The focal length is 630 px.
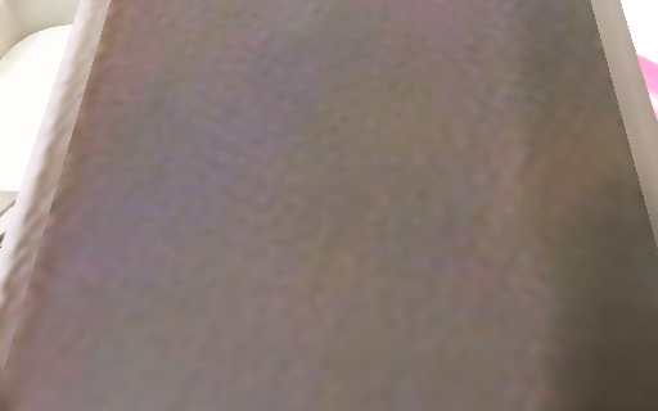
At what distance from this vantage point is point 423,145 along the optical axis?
0.06m

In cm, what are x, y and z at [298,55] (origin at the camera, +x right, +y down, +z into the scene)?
(-0.3, -1.5, 6.4)

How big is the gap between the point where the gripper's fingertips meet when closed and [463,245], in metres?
0.02

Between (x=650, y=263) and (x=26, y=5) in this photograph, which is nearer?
(x=650, y=263)

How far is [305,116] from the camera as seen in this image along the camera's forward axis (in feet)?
0.20

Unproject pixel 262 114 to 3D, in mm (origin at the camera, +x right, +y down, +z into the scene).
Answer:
(-6, -9, 60)

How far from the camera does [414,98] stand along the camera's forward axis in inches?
2.41

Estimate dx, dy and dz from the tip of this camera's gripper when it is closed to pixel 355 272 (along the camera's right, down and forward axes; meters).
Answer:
(0.001, -0.001, -0.019)

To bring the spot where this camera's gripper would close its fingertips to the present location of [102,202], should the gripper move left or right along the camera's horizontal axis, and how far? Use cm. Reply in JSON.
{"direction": "left", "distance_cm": 2.2}

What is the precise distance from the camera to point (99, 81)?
0.06 meters

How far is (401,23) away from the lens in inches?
2.61

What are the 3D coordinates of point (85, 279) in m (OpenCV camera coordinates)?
(-0.020, 0.006, 0.052)

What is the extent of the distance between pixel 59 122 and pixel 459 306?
0.04 metres

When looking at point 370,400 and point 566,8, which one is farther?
point 566,8

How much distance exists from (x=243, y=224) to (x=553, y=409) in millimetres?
29

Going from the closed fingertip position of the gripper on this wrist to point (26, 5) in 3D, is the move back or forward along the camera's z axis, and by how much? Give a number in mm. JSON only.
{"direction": "forward", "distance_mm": 209}

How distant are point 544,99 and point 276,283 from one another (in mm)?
31

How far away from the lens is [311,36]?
6.5 cm

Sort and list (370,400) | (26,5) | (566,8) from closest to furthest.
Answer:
(370,400), (566,8), (26,5)

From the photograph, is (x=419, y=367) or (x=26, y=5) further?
(x=26, y=5)

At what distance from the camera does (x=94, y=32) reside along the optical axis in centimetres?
6.6

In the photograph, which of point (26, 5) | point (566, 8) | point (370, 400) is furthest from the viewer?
point (26, 5)

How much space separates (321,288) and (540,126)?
0.03 meters

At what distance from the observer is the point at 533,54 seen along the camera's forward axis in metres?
0.06

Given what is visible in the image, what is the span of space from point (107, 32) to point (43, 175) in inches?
0.69

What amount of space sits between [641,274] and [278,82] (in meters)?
0.04

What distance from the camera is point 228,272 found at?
52 mm
